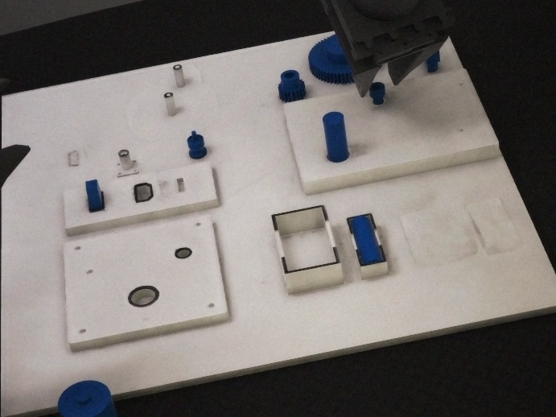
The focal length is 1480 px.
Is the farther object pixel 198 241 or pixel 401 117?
pixel 401 117

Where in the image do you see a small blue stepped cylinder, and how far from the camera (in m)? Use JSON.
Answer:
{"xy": [376, 90], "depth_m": 1.160}

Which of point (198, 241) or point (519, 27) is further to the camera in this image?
point (519, 27)

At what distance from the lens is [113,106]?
124.2 cm

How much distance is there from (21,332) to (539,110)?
439 millimetres

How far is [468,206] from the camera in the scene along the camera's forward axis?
1.080 m

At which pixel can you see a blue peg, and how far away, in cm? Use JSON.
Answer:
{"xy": [337, 155], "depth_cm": 111.7}

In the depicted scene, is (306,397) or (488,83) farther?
(488,83)

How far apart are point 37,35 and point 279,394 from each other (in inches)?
20.79

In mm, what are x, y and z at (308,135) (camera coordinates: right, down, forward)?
(24, -56, 1151)

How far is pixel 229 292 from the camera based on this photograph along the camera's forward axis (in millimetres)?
1043

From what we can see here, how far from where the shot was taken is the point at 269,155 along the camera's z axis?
1.160m

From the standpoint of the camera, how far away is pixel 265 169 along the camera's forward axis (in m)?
1.147

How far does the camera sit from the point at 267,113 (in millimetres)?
1204

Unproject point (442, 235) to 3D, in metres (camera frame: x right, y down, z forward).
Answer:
(0.118, 0.019, 1.059)

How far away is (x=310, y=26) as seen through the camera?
4.296ft

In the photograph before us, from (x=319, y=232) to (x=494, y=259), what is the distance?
13.1 cm

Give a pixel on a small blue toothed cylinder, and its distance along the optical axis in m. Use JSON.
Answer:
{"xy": [294, 83], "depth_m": 1.203}

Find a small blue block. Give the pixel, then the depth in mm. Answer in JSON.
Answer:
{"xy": [93, 201], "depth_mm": 1119}

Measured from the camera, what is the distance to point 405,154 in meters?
1.115

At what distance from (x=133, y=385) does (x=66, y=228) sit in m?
0.173
